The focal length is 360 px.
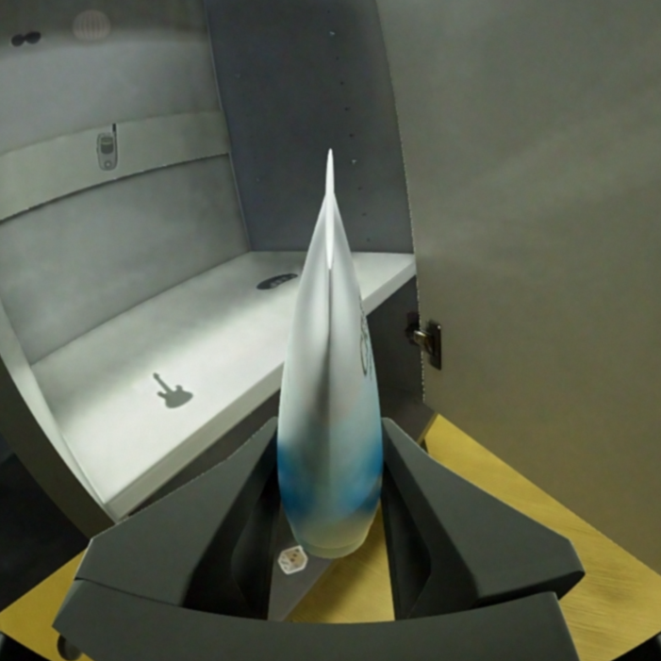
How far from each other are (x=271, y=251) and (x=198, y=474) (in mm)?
334

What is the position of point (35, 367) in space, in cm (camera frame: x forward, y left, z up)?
(29.8, 32.6, -4.2)

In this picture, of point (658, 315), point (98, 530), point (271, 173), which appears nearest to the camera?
point (98, 530)

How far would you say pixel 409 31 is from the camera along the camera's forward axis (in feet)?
0.768

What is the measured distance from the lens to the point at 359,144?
0.362 metres

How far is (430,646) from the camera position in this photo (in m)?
0.030

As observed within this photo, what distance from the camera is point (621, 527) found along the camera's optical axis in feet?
0.665

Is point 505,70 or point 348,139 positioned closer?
point 505,70

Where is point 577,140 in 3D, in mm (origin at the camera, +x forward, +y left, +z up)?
(163, -154, 118)

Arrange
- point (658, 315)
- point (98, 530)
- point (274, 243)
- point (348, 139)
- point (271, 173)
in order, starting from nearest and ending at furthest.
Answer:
point (98, 530) → point (658, 315) → point (348, 139) → point (271, 173) → point (274, 243)

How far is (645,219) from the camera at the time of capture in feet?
0.466

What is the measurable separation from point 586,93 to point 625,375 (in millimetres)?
187

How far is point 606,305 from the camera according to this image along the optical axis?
187 millimetres

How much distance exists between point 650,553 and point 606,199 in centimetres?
29.2

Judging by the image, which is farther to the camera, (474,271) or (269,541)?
(474,271)

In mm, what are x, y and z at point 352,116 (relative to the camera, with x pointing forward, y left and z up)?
(348, -23, 239)

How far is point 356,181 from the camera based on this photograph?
387mm

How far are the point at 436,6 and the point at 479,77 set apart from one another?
0.264 ft

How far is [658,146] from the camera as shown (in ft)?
0.380

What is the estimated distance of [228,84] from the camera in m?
0.417

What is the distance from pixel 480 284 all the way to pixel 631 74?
21.5cm

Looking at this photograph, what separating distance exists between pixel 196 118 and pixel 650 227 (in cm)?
52.2

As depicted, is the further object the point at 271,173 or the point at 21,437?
the point at 271,173
